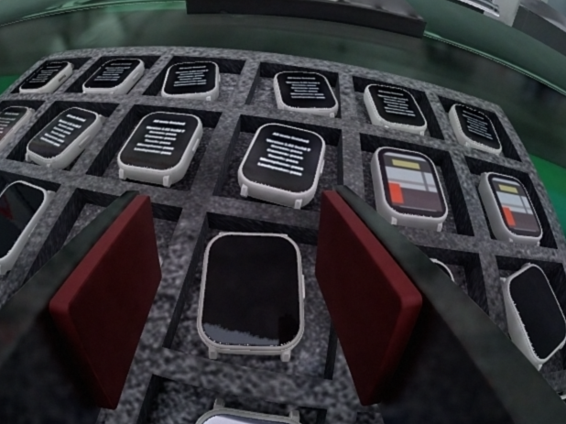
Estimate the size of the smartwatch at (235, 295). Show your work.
Actual size: about 3.8 cm
Edges: (199, 294), (304, 298)
Apparent size = sqrt((304 - 199)^2 + (298 - 294)^2) = 105 px
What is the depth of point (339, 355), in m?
0.091
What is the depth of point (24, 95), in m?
0.204
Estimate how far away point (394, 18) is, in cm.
45.0
